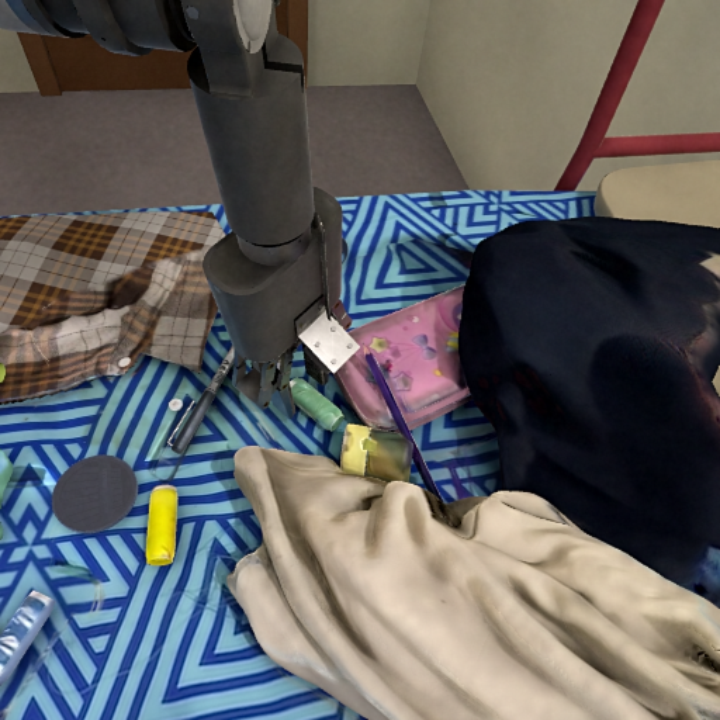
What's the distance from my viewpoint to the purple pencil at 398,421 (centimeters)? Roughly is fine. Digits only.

48

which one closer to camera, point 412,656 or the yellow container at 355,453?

point 412,656

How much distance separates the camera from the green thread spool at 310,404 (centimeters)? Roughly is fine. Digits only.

51

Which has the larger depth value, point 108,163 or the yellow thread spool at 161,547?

point 108,163

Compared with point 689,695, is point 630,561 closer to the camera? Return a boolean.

false

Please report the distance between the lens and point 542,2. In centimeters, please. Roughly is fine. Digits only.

140

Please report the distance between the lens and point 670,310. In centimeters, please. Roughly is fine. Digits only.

45

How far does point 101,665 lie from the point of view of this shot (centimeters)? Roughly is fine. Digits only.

40

